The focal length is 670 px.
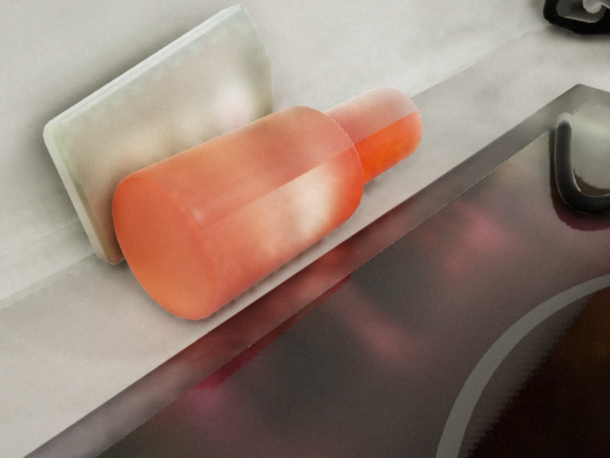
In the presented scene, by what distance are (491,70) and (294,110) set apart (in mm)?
137

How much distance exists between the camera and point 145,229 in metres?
0.13

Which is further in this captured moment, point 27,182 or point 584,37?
point 584,37

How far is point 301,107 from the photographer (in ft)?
0.49

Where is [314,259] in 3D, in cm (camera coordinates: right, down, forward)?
(0.2, 0.7, 15.5)

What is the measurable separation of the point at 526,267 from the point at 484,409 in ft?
0.14

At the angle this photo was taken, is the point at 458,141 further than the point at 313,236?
Yes

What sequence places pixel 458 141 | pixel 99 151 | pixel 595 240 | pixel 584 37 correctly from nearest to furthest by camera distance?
1. pixel 99 151
2. pixel 595 240
3. pixel 458 141
4. pixel 584 37

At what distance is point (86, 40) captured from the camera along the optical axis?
0.14m

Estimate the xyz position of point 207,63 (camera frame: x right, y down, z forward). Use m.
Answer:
(-0.020, -0.034, 0.140)

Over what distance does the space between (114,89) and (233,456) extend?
6.9 cm

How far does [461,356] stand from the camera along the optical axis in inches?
4.84

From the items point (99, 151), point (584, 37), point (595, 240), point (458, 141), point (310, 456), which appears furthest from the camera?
point (584, 37)

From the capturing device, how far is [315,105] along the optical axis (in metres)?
0.21

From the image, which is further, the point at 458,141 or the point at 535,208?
the point at 458,141

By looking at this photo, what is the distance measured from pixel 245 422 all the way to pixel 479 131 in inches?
5.49

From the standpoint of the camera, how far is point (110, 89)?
125 mm

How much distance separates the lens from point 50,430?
0.11m

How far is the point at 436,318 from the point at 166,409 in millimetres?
54

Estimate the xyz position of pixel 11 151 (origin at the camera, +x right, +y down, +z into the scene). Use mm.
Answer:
(-60, -16, 138)

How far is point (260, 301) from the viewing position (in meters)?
0.13

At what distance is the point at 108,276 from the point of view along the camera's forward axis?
147 mm

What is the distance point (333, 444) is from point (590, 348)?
5.4 cm
